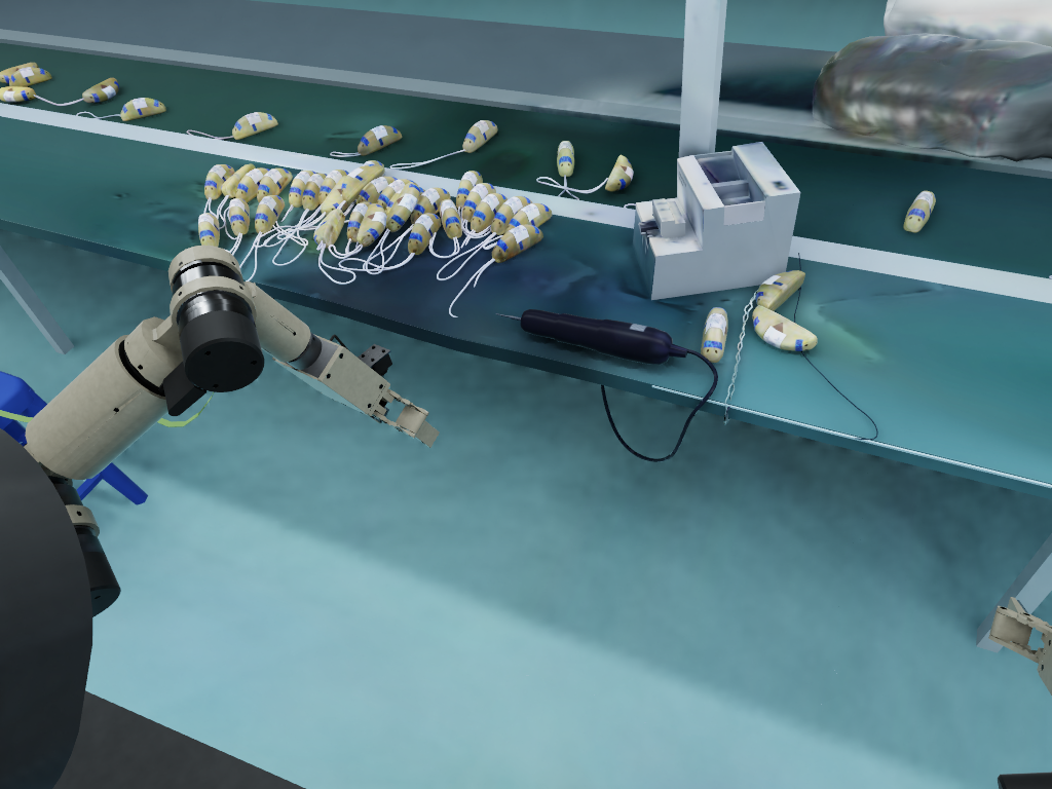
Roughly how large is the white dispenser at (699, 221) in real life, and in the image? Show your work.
True span ≈ 21.9 cm
Edges: (634, 231), (798, 208)
Span in the image = sqrt((798 - 634)^2 + (231 - 208)^2) = 166 px
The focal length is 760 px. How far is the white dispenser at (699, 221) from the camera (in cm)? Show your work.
Depth = focal length * true span / span in the image = 760 * 21.9 / 166 = 100.3 cm
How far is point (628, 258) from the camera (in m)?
1.141
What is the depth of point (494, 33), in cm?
173.8
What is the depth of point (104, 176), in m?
1.457
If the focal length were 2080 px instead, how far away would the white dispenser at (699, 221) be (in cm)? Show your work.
Depth = focal length * true span / span in the image = 2080 * 21.9 / 166 = 274.4 cm
